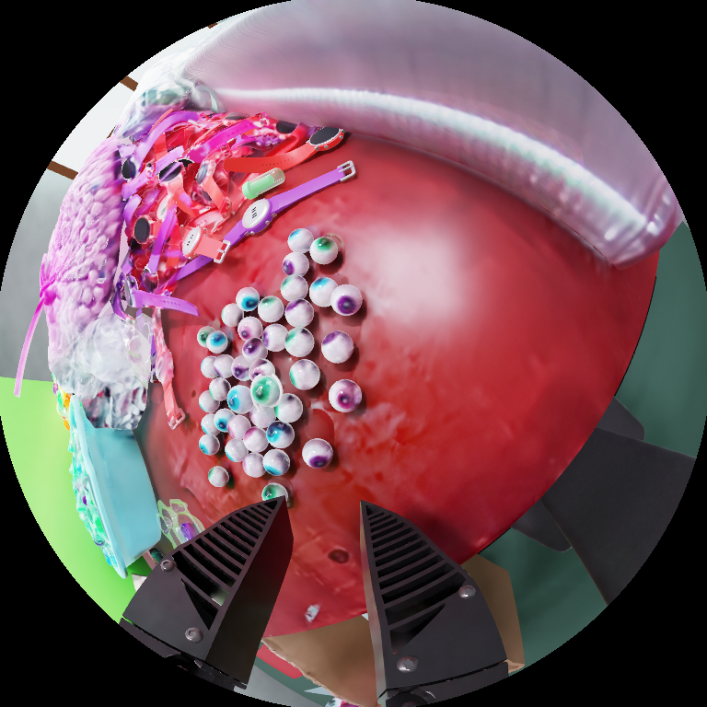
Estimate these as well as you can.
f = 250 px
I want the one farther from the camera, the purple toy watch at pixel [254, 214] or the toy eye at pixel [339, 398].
The purple toy watch.
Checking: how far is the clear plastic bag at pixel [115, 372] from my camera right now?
Approximately 0.196 meters.
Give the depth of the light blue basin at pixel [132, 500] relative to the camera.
Approximately 0.190 meters.
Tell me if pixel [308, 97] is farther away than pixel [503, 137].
Yes.
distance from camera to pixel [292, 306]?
Approximately 0.146 meters.
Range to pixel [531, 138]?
Approximately 0.063 meters.
